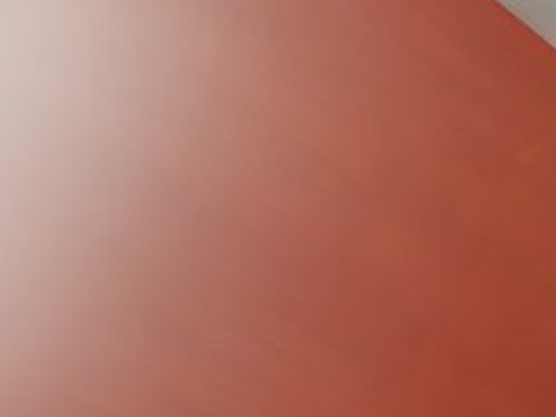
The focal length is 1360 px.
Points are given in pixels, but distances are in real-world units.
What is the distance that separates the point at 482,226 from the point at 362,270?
0.05 metres

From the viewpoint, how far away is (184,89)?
15.09 inches

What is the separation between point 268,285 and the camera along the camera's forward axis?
40.6 centimetres

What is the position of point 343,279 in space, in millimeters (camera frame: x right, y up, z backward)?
(20, -22, -421)

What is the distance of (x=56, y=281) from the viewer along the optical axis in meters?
0.37

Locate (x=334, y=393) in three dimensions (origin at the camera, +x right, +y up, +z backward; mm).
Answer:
(18, -57, -424)

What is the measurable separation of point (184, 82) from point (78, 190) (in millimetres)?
43

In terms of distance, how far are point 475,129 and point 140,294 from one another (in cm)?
12.9

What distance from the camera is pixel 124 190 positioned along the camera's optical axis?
0.38 meters

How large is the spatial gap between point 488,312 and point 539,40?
0.09 metres

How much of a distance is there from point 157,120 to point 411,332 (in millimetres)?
116

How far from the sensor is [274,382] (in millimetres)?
412

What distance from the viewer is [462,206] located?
44.3 centimetres

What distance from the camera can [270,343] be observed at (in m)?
0.41

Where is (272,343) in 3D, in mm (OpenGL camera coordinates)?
(-2, -40, -410)

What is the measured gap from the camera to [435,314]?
1.451 ft

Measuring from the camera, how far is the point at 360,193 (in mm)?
420

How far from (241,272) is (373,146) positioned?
0.194 feet
